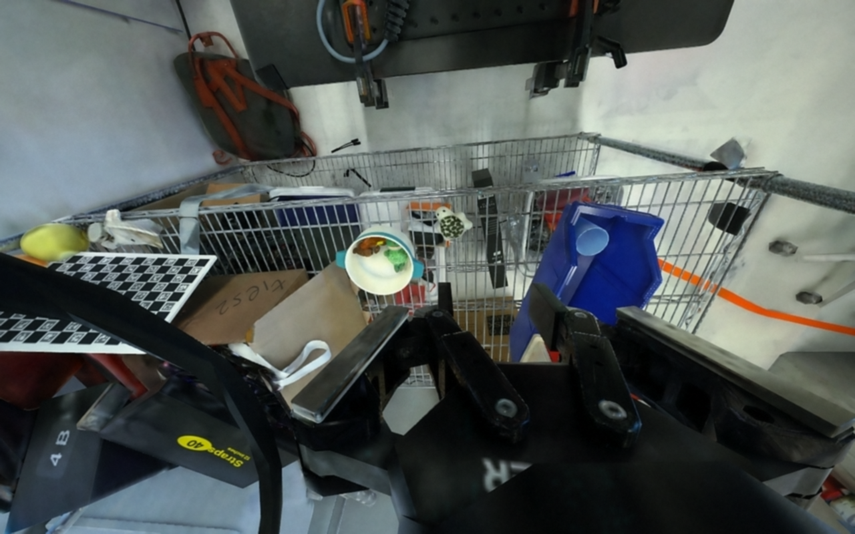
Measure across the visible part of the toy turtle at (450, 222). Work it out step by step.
Physical size ≈ 6.4 cm
Opposite edges: (438, 208), (462, 235)
Size in pixels = sqrt((462 - 438)^2 + (235 - 208)^2) = 36 px
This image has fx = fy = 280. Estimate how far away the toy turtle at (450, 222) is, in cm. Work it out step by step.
Distance = focal length * physical size / size in pixels = 280 * 6.4 / 36 = 49.8 cm
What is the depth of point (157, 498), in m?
0.63
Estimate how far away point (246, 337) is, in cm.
40.8
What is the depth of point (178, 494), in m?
0.64
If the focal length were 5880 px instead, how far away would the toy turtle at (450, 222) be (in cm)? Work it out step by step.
Distance = focal length * physical size / size in pixels = 5880 * 6.4 / 36 = 1045.3 cm
